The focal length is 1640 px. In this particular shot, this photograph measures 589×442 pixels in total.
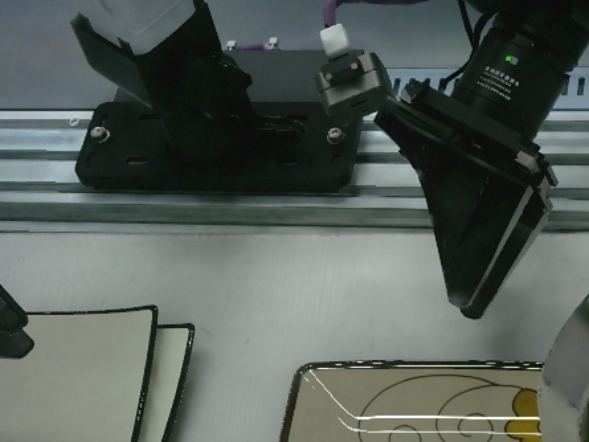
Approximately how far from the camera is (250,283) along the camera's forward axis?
1.09 meters

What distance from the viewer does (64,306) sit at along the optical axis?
1111mm

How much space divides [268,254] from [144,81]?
153mm

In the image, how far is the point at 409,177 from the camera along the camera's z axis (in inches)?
43.95

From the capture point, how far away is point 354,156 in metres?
1.12

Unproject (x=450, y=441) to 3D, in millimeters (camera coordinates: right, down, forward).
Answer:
(92, 129, 957)

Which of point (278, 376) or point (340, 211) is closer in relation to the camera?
point (278, 376)

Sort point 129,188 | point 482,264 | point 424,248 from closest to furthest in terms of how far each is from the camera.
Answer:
1. point 482,264
2. point 424,248
3. point 129,188

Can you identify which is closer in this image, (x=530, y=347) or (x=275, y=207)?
(x=530, y=347)

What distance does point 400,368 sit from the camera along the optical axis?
983 mm

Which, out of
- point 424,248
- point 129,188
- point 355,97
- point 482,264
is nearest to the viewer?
point 482,264

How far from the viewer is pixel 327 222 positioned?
44.57 inches

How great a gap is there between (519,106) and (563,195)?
0.15 meters

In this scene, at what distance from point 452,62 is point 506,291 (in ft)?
0.68

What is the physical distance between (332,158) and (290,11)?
17.1 centimetres

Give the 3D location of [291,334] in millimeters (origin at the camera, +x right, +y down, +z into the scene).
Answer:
(-2, 73, 1056)

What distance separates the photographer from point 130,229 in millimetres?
1160

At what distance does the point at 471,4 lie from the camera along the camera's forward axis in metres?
0.96

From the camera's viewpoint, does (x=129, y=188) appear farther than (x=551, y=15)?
Yes

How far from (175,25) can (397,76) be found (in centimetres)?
21.6

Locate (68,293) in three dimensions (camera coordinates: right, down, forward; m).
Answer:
(-0.154, 0.049, 1.117)

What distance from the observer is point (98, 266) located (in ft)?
3.70

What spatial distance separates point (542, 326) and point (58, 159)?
1.301ft
